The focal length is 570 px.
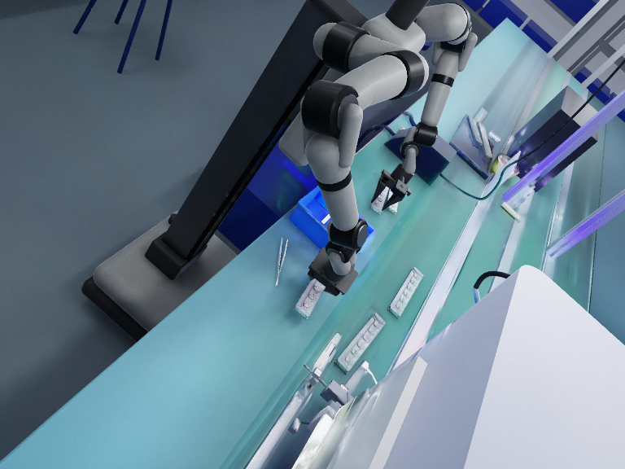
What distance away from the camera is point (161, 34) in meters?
2.774

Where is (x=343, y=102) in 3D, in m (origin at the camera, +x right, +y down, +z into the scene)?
(0.049, -0.211, 0.904)

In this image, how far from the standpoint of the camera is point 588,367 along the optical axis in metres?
0.766

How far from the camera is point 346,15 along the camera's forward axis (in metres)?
1.267

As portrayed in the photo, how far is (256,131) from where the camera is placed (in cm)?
148.3

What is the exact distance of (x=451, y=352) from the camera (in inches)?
32.23

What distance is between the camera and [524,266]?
0.841 m

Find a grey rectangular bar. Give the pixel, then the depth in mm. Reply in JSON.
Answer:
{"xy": [368, 328], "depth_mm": 1404}

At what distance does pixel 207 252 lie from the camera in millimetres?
2027

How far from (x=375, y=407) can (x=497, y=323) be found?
0.238 meters

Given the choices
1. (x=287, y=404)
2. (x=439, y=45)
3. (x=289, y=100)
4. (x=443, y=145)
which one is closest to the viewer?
(x=287, y=404)

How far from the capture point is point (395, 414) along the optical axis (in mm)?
777

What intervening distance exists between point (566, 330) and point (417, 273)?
86.1 centimetres

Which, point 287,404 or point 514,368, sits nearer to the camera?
point 514,368

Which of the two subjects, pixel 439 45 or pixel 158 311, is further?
pixel 158 311

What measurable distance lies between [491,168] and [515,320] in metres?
1.770

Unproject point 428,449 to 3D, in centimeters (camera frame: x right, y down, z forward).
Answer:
(13.0, 24.2, 63.7)

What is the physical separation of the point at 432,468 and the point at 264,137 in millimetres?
1048
